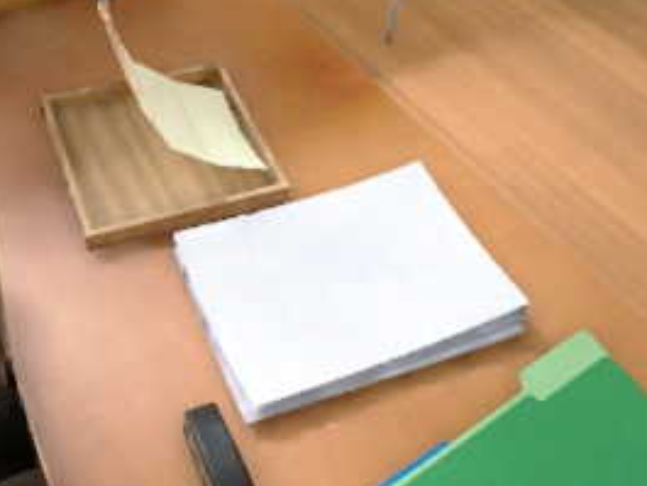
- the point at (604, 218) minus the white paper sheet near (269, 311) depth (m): 1.23
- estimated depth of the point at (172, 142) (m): 0.87
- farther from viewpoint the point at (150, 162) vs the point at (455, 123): point at (455, 123)
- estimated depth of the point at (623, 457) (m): 0.77
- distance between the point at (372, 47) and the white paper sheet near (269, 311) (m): 1.69
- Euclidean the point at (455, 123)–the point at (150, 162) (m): 1.41
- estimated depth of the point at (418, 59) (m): 2.39
